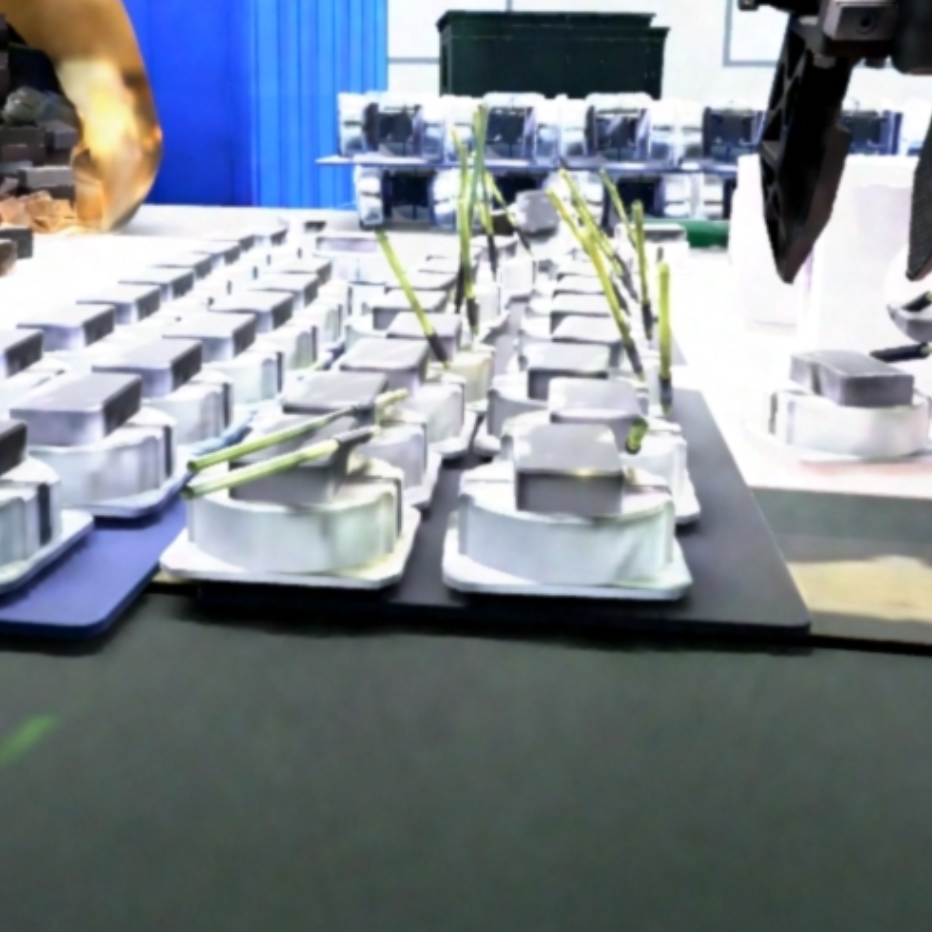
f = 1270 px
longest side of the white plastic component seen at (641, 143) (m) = 0.08
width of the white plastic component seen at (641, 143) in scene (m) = 0.05
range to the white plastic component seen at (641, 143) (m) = 0.92
